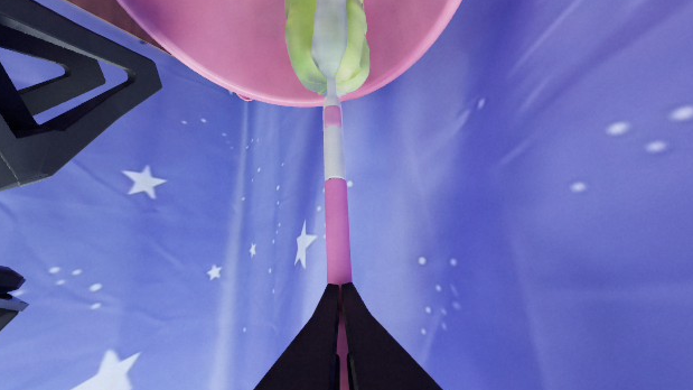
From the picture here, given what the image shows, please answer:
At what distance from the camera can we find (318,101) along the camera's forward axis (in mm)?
219

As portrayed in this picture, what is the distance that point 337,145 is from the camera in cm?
11.3

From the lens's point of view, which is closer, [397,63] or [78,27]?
[78,27]

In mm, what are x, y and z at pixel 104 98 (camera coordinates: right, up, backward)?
(-112, 45, -106)

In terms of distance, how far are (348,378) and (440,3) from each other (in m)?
0.213

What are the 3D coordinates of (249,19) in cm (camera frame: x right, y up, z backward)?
(-9.2, 16.4, -21.5)

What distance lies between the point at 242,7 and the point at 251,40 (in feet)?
0.106

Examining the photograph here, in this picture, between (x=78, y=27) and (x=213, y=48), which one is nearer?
(x=78, y=27)

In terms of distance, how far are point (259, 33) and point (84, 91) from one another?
0.143 meters

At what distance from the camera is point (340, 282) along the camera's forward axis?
0.305ft

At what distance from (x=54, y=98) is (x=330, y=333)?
0.193 metres

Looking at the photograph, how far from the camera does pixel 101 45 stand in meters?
0.102

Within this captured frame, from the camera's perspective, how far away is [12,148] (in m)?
0.075

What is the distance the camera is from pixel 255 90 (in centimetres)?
20.5

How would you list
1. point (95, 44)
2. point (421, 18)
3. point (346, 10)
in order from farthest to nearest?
1. point (421, 18)
2. point (346, 10)
3. point (95, 44)

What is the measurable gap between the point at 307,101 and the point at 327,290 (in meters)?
0.184

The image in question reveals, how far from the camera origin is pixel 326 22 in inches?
4.72

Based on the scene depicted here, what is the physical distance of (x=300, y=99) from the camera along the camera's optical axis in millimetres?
218

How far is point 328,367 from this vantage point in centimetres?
5.0

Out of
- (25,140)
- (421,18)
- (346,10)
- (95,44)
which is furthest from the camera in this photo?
(421,18)

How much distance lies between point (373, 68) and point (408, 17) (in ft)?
0.145

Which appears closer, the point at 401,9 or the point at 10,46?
the point at 10,46

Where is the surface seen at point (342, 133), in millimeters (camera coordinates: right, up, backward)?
(-3, 32, -119)
